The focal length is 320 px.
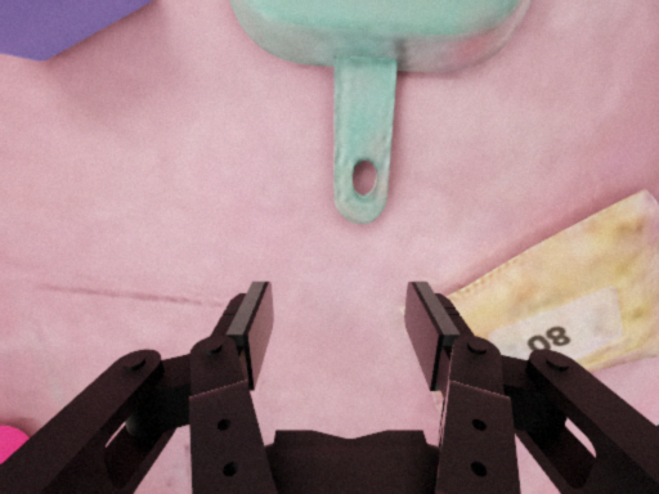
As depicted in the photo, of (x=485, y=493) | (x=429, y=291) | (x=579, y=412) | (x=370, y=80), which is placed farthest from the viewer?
(x=370, y=80)

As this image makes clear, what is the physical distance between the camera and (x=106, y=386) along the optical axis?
0.075 m

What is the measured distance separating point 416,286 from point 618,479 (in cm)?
7.1

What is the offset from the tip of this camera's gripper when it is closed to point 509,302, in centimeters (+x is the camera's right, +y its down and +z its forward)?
(9.8, 0.9, 5.1)

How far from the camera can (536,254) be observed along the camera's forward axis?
0.180 meters

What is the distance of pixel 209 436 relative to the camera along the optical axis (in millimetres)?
58

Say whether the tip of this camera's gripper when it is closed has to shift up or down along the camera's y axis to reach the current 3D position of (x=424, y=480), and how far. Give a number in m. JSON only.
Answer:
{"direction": "down", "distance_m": 0.018}

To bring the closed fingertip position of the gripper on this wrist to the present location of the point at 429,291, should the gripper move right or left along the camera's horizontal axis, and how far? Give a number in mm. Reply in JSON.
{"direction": "right", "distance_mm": 33}

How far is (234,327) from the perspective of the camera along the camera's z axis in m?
0.098

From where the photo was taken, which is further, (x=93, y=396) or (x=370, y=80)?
(x=370, y=80)

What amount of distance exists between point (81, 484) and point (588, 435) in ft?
0.339

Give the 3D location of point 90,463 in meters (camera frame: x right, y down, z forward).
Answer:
(-0.048, 0.043, 0.064)

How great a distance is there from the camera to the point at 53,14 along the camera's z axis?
0.399 feet

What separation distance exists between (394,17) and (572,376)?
13.4 centimetres

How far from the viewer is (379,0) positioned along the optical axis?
122 millimetres

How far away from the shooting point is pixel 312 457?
0.061 metres

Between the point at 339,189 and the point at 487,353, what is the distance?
0.105 meters

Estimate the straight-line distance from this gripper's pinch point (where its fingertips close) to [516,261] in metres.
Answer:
0.116

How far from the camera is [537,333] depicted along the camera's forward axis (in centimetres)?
18.2

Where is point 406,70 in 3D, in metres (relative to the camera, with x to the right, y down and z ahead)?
(0.036, -0.084, 0.151)

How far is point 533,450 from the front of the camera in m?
0.084

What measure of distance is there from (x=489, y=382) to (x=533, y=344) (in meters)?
0.136

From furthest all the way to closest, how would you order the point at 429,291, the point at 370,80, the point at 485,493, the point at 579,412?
1. the point at 370,80
2. the point at 429,291
3. the point at 579,412
4. the point at 485,493

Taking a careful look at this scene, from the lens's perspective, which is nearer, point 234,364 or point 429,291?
point 234,364

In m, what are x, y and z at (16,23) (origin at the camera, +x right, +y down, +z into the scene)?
(-0.116, -0.082, 0.118)

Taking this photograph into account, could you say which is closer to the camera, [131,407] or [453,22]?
[131,407]
